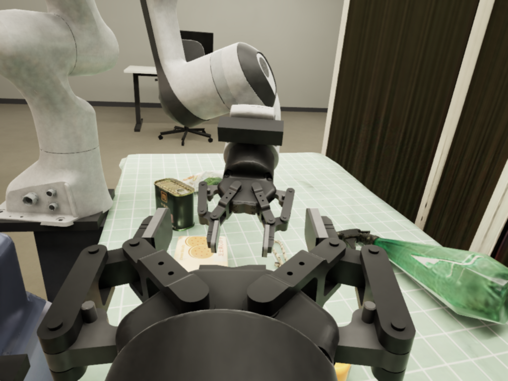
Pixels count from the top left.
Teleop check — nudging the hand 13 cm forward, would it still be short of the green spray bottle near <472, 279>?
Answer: Yes
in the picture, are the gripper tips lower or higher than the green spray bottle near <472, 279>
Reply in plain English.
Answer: The gripper tips are higher in the picture.
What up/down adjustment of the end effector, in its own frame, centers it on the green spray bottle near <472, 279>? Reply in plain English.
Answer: Offset is 21.9 cm down.
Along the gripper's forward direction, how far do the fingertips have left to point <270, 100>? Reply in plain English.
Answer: I'd say 35.6 cm.
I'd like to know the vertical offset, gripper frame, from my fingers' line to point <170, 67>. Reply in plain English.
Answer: It's 5.9 cm up.
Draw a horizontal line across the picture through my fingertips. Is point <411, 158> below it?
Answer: No.
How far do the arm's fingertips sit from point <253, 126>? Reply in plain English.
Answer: About 27.0 cm.
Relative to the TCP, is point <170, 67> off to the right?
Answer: No
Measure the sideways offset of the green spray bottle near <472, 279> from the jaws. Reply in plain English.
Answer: Something like 32.9 cm right.
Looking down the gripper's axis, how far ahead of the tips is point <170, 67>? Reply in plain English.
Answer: 37.2 cm in the pointing direction.
